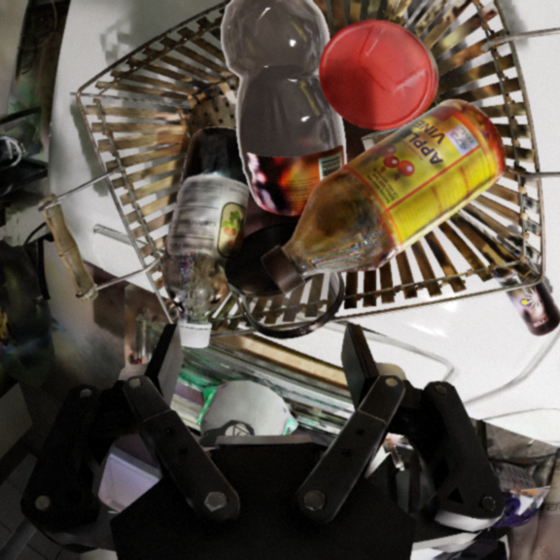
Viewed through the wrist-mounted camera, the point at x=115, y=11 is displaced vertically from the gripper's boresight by 9.2 inches up.
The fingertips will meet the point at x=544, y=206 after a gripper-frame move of 11.0 inches to the right, 1.7 inches up and 5.0 inches forward.
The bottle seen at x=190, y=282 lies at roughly 10.9 inches from the camera.
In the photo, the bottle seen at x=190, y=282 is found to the left of the gripper.
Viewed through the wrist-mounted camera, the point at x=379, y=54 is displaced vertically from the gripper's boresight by 5.3 inches up.
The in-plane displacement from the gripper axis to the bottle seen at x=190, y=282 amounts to 2.2 inches to the left and 1.1 inches down.
